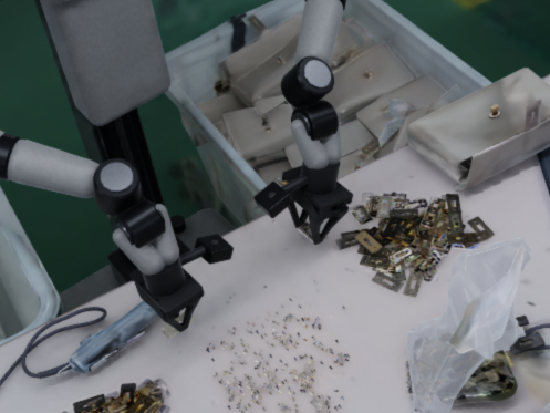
(1) Which is the closer of the two, the spot at pixel [177, 311] or the beige box at pixel [500, 115]?
Solution: The spot at pixel [177, 311]
(2) Find the distance between the spot at pixel [477, 370] and the beige box at pixel [500, 115].
Solution: 0.50m
(3) i need the depth for the spot at pixel [477, 370]
Solution: 1.46m
(4) Between the spot at pixel [112, 124] and the spot at pixel [187, 291], what's closest to the camera?
Solution: The spot at pixel [187, 291]
(5) Less than 1.1m from the camera: is that where the spot at pixel [549, 116] is? Answer yes or no.
Solution: No
